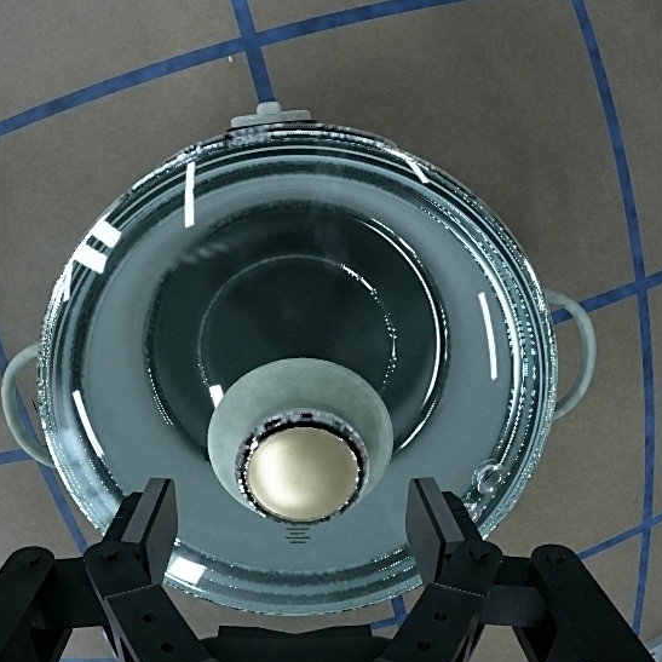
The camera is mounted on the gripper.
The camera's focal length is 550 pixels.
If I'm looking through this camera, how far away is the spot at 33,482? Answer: It's about 15.2 in away.
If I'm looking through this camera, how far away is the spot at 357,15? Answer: It's about 12.5 in away.
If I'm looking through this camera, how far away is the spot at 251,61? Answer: It's about 12.6 in away.
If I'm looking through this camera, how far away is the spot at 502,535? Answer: It's about 17.0 in away.
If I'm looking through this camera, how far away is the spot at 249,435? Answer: It's about 7.3 in away.
